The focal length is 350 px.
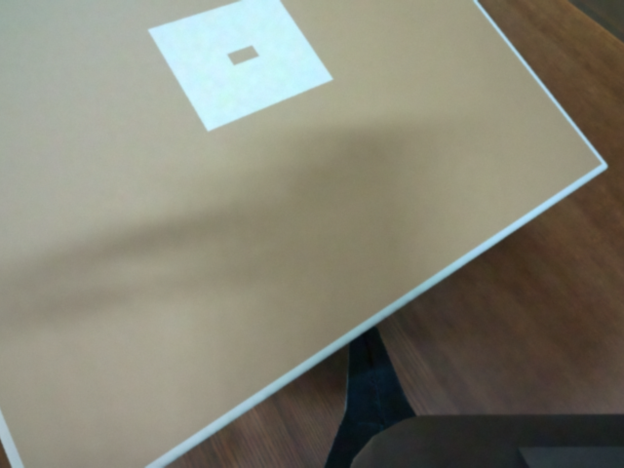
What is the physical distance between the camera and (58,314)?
86 mm

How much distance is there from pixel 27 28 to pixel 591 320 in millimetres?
280

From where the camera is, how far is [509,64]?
0.124 meters

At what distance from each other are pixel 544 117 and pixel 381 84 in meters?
0.059

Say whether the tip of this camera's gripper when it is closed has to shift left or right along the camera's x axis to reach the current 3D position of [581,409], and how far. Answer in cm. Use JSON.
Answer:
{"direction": "right", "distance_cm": 13.1}

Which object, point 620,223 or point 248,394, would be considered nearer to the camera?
point 248,394

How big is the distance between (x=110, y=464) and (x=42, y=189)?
6.8cm

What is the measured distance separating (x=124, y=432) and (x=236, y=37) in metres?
0.112

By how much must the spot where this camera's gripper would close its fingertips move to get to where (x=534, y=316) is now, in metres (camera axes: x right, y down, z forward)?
(0.115, 0.012, 0.081)

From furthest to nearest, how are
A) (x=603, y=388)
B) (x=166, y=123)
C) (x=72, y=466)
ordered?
(x=603, y=388) > (x=166, y=123) > (x=72, y=466)

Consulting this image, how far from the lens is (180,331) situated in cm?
8.8

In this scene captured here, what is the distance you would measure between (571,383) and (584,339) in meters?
0.026

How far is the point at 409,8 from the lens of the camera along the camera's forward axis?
12.6cm

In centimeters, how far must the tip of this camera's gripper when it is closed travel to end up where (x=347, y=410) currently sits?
4.0

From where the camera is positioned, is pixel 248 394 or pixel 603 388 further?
pixel 603 388

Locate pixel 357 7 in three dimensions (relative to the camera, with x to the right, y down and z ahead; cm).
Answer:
(1.6, -7.9, 12.3)

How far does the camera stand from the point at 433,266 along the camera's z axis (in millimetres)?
99

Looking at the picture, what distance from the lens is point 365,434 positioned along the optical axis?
0.257 ft

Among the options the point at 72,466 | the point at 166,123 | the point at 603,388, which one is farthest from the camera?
the point at 603,388

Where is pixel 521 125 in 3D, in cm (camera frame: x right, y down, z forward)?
(7.2, -3.7, 11.7)

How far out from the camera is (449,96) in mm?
117

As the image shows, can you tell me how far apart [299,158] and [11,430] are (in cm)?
9.2

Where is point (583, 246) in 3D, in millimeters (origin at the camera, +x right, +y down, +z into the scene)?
(164, 7, 204)

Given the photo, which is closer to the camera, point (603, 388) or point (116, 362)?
point (116, 362)

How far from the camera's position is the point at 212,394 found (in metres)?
0.084

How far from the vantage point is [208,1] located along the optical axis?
116 mm

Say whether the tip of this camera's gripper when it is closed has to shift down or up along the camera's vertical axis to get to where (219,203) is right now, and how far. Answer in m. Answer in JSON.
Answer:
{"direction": "up", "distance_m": 0.045}
